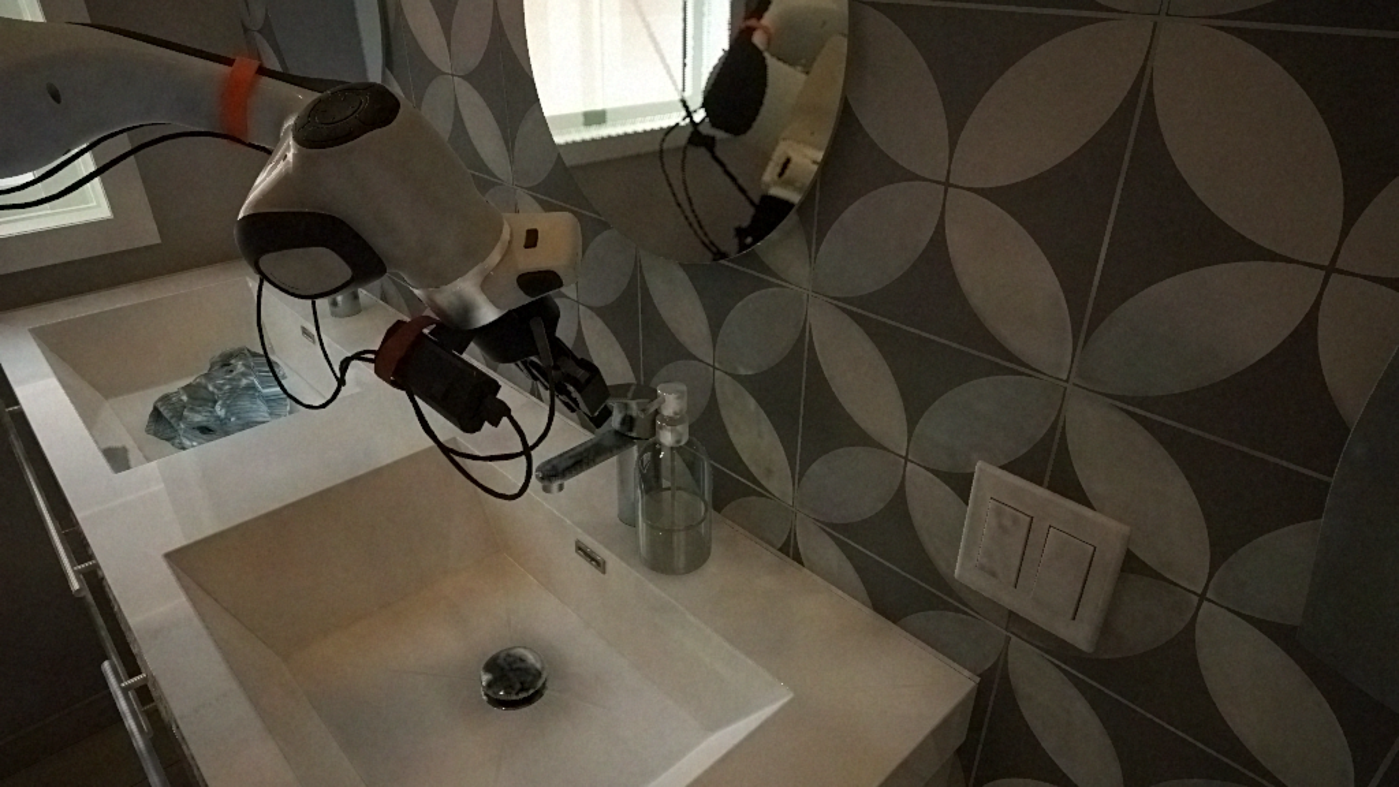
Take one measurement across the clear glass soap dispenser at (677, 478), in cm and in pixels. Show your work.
Physical size ≈ 7.3 cm
Edges: (633, 478), (711, 478)
Size in pixels = 711 - 633 = 78 px
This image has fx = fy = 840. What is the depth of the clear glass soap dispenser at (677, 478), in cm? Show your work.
Depth = focal length * physical size / size in pixels = 840 * 7.3 / 78 = 78.6 cm
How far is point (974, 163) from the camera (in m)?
0.552
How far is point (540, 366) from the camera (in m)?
0.714
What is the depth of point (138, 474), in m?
0.964
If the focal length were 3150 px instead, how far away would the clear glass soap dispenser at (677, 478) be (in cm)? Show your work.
Depth = focal length * physical size / size in pixels = 3150 * 7.3 / 78 = 294.8 cm
